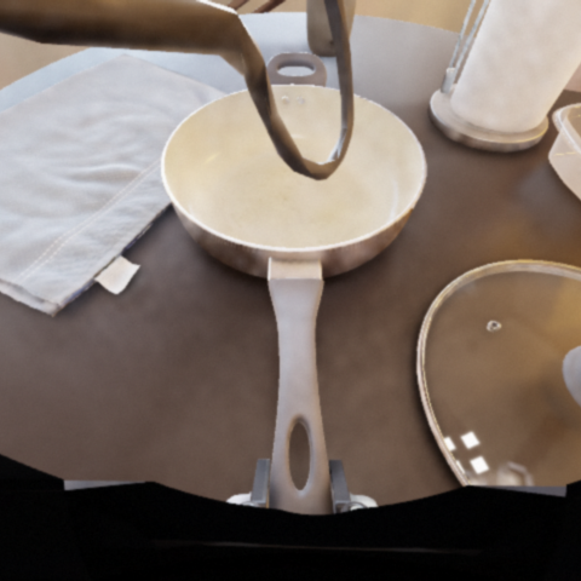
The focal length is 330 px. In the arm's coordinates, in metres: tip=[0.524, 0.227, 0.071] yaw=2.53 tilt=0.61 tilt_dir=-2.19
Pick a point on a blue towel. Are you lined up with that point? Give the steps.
Blue towel: at (4, 212)
Spot straight below the gripper: (297, 484)
Gap right in the picture ≈ -0.332 m
Gap up in the picture ≈ 0.268 m
Picture right, in the arm's axes = (cos(yaw), sin(yaw)) = (cos(2.53), sin(2.53)) = (-0.819, 0.574)
Picture up, in the arm's axes = (-sin(yaw), cos(yaw)) = (-0.574, -0.819)
Move = gap right * picture right + gap up * picture up = -0.332 * (-0.819, 0.574) + 0.268 * (-0.574, -0.819) = (0.118, -0.410) m
Goal = tip + move = (0.524, 0.227) + (0.118, -0.410) = (0.642, -0.183) m
Length of the move = sqrt(0.118^2 + (-0.410)^2) = 0.427 m
Lined up (within 0.02 m)? 0.427 >= 0.02, so no
